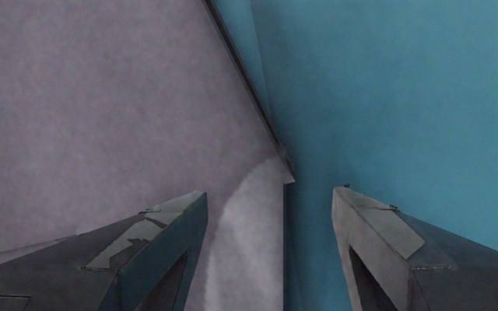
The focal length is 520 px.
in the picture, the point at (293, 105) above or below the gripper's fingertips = Above.
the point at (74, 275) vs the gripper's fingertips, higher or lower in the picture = Lower.
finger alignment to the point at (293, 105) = Right 0.9 cm, up 1.5 cm.
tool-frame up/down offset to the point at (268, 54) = Up 3.1 cm.
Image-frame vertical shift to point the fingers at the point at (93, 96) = Up.
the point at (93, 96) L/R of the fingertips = Left.
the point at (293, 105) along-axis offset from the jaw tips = 4.1 cm.
